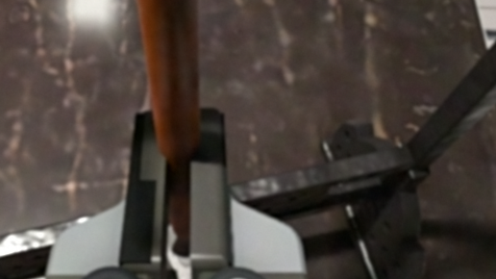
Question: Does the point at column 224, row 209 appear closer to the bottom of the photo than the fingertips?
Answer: yes

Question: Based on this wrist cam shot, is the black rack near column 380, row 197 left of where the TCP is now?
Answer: no

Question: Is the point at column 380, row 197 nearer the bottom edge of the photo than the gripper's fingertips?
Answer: yes

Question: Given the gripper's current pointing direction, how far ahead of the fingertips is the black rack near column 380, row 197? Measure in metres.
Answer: about 0.072 m

